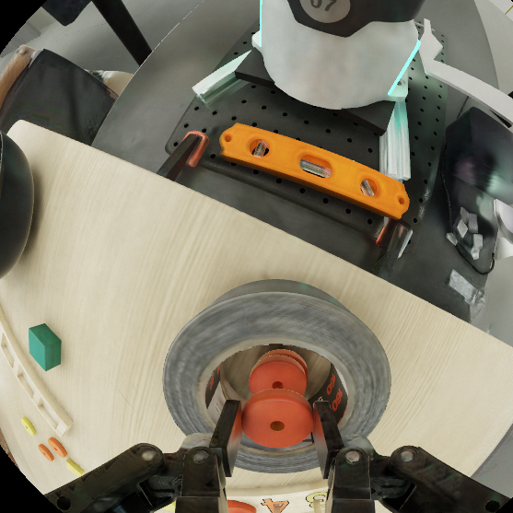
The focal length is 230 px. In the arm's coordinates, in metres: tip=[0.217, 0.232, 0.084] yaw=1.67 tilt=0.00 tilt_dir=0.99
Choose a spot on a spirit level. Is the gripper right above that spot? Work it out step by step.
Spirit level: at (335, 182)
Spot straight below the gripper: (277, 369)
Gap right in the picture: about 0.054 m
Gap up in the picture: about 0.148 m
Picture right, in the arm's axes = (cos(yaw), sin(yaw)) = (cos(1.67), sin(1.67)) = (-0.099, 0.995)
Picture up, in the arm's axes = (-sin(yaw), cos(yaw)) = (-0.995, -0.099)
Move = gap right * picture right + gap up * picture up = 0.054 * (-0.099, 0.995) + 0.148 * (-0.995, -0.099) = (-0.153, 0.039) m
Goal = tip + move = (0.217, 0.232) + (-0.153, 0.039) = (0.064, 0.271) m
Length of the move = sqrt((-0.153)^2 + 0.039^2) = 0.158 m
Lined up (within 0.02 m)? 0.158 >= 0.02, so no
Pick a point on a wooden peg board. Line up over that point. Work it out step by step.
Wooden peg board: at (281, 501)
Spot straight below the gripper: (277, 369)
Gap right in the picture: about 0.004 m
Gap up in the picture: about -0.167 m
Picture right, in the arm's axes = (cos(yaw), sin(yaw)) = (cos(1.67), sin(1.67)) = (-0.099, 0.995)
Picture up, in the arm's axes = (-sin(yaw), cos(yaw)) = (-0.995, -0.099)
Move = gap right * picture right + gap up * picture up = 0.004 * (-0.099, 0.995) + (-0.167) * (-0.995, -0.099) = (0.166, 0.021) m
Goal = tip + move = (0.217, 0.232) + (0.166, 0.021) = (0.383, 0.253) m
Length of the move = sqrt(0.166^2 + 0.021^2) = 0.167 m
Lined up before the move (within 0.02 m)? 0.167 >= 0.02, so no
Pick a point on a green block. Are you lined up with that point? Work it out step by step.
Green block: at (51, 358)
Spot straight below the gripper: (277, 369)
Gap right in the picture: about -0.222 m
Gap up in the picture: about -0.023 m (measured parallel to the ground, though from here the point appears above the landing spot)
Picture right, in the arm's axes = (cos(yaw), sin(yaw)) = (cos(1.67), sin(1.67)) = (-0.099, 0.995)
Picture up, in the arm's axes = (-sin(yaw), cos(yaw)) = (-0.995, -0.099)
Move = gap right * picture right + gap up * picture up = -0.222 * (-0.099, 0.995) + (-0.023) * (-0.995, -0.099) = (0.045, -0.219) m
Goal = tip + move = (0.217, 0.232) + (0.045, -0.219) = (0.262, 0.013) m
Length of the move = sqrt(0.045^2 + (-0.219)^2) = 0.224 m
Lined up (within 0.02 m)? 0.224 >= 0.02, so no
